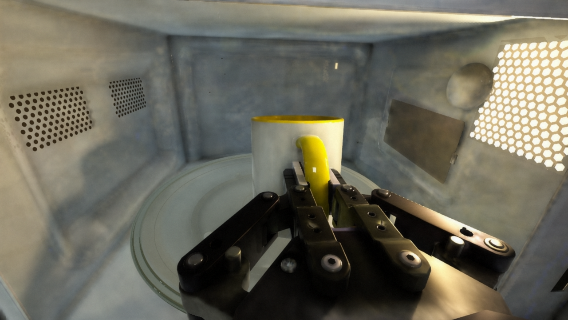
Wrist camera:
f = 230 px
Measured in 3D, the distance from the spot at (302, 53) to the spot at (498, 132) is 250 mm.
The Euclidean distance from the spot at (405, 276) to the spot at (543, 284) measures 149 mm.
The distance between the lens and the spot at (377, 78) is 302 mm.
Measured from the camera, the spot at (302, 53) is 324 mm away.
